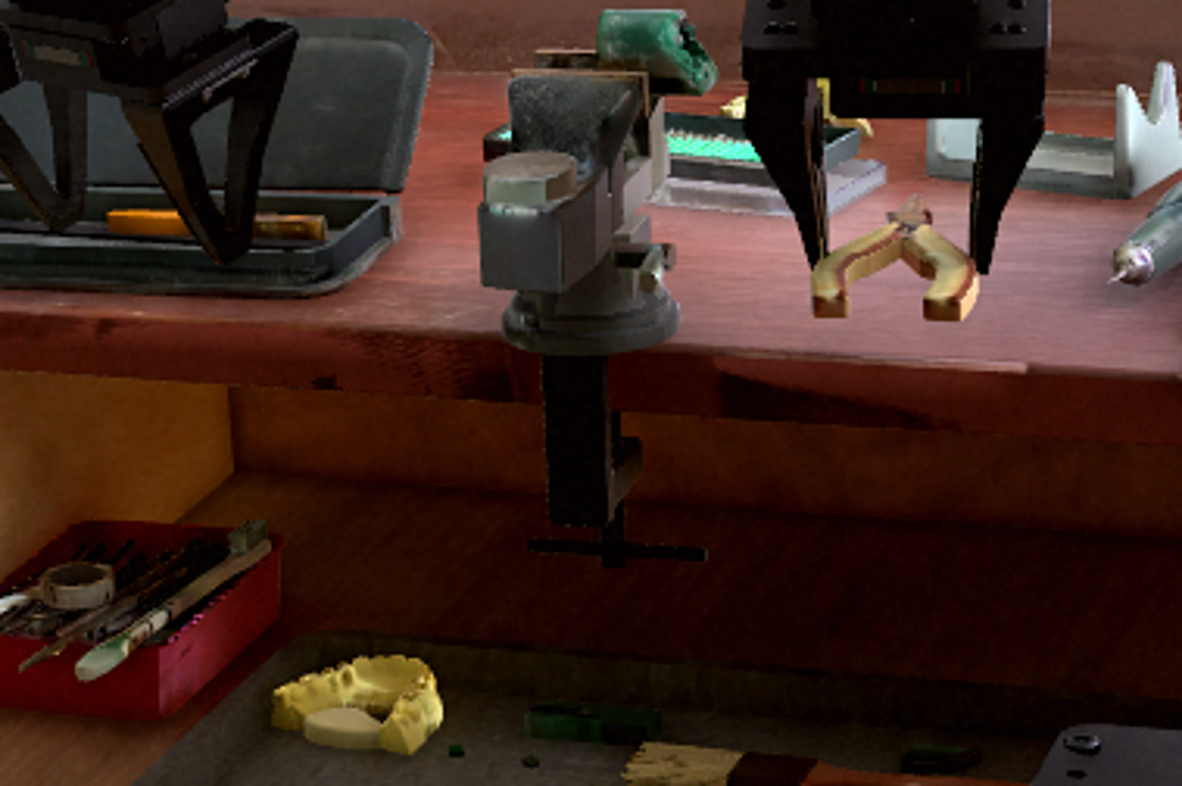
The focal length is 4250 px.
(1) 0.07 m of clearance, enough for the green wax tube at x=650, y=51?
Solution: yep
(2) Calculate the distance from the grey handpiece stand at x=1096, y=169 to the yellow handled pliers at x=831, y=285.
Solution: They're about 0.32 m apart.
